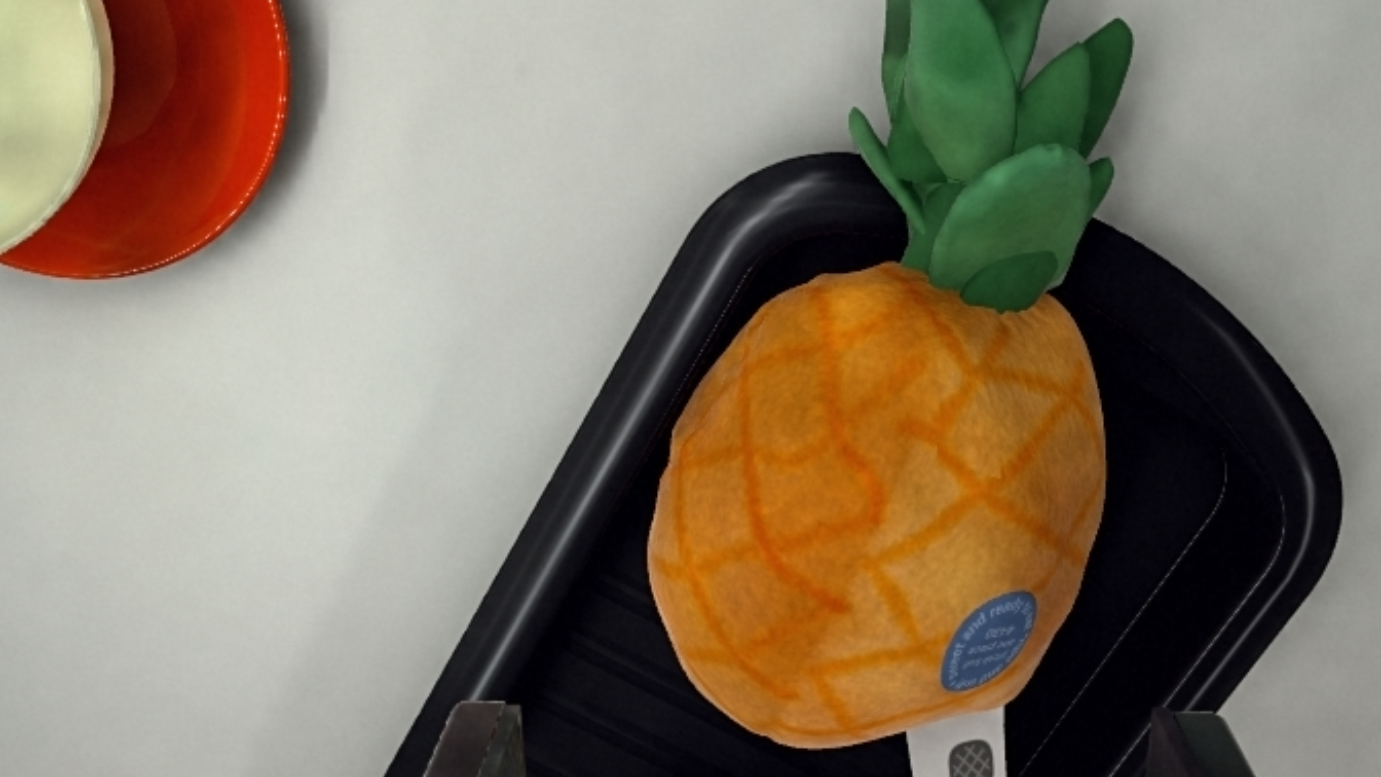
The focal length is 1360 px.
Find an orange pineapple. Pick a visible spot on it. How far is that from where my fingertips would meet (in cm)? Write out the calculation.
Where the fingertips would meet: at (834, 739), depth: about 17.6 cm
Orange pineapple: at (903, 519), depth: about 22.1 cm
Ahead = object depth - fingertip depth = 22.1 - 17.6 = 4.5 cm
Right of the fingertips: about 1.3 cm
Down from the fingertips: about -2.5 cm
Straight-line distance = sqrt(ahead^2 + right^2 + down^2) = sqrt(4.5^2 + 1.3^2 + (-2.5)^2) = 5.3 cm
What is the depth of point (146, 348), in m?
0.303
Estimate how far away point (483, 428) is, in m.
0.309
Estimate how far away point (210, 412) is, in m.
0.308
